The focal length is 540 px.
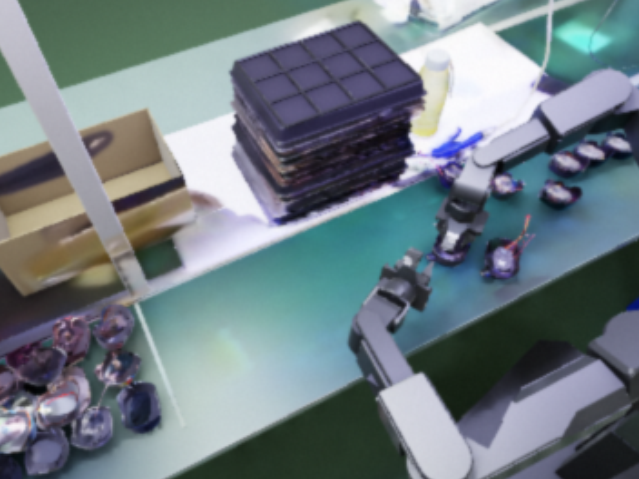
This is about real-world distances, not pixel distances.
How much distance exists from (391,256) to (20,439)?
0.873m

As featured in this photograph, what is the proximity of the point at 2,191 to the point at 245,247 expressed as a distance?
627 mm

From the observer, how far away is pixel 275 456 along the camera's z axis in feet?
5.709

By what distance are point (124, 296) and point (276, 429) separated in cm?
83.1

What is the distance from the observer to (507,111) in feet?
5.287

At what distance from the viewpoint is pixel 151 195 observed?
1.195 m

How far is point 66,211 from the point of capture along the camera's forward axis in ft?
4.514

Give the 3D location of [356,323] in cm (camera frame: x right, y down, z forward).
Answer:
(6.3, 14.7, 93.3)

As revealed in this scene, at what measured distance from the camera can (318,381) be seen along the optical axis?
1.105 metres

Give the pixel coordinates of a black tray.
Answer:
(284, 82)

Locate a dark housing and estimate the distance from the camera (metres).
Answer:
[133, 407], 1.036 metres

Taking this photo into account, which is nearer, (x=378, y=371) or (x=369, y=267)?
(x=378, y=371)

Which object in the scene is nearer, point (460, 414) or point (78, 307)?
point (78, 307)

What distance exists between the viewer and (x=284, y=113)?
1.125 m

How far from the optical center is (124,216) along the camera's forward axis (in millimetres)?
1200

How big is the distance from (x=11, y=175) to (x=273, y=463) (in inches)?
45.78

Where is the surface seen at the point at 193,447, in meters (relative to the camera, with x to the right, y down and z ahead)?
(-0.246, 0.404, 1.019)

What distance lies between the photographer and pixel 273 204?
4.158 ft
